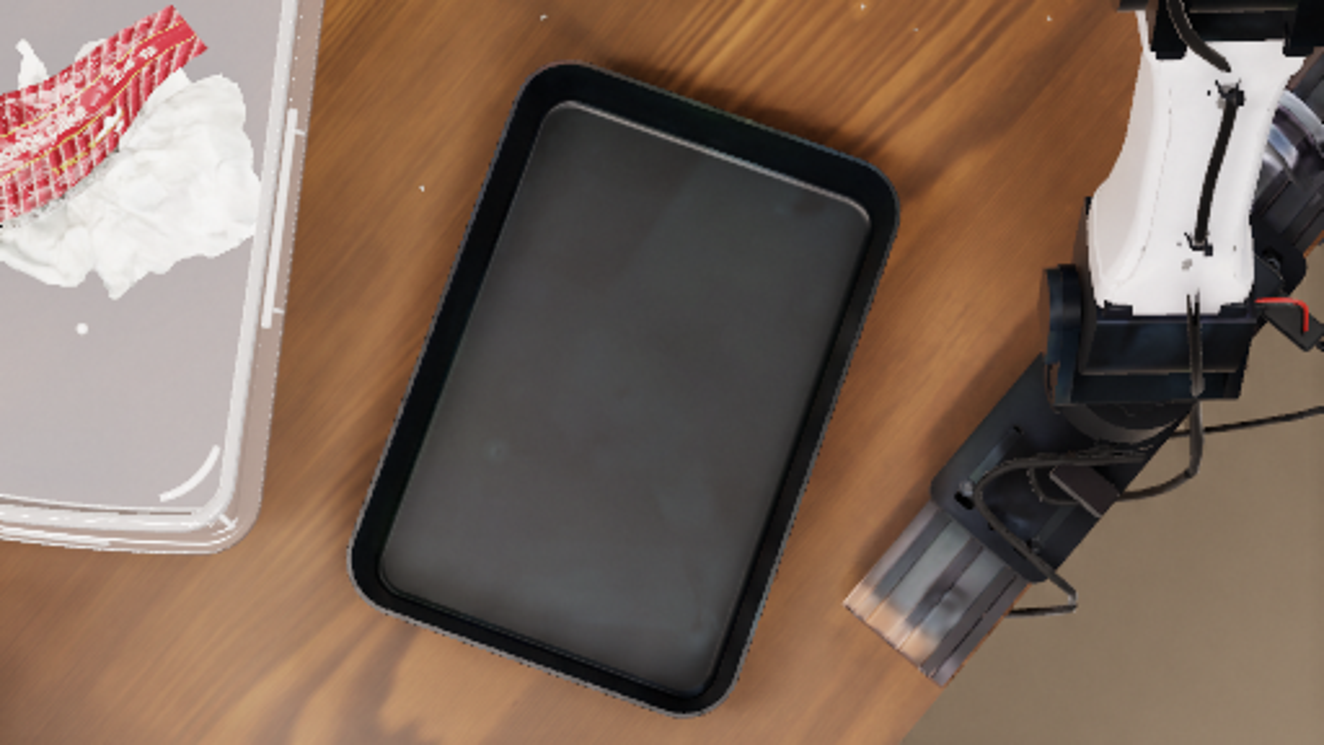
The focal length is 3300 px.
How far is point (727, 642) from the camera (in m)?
1.532
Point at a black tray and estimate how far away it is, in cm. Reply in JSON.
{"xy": [709, 288], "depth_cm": 155.5}
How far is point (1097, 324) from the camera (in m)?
1.377
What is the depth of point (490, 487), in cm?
154.3
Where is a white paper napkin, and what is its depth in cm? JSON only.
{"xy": [177, 143], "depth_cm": 153.5}
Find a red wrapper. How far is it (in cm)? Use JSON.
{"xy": [120, 78], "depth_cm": 153.3}
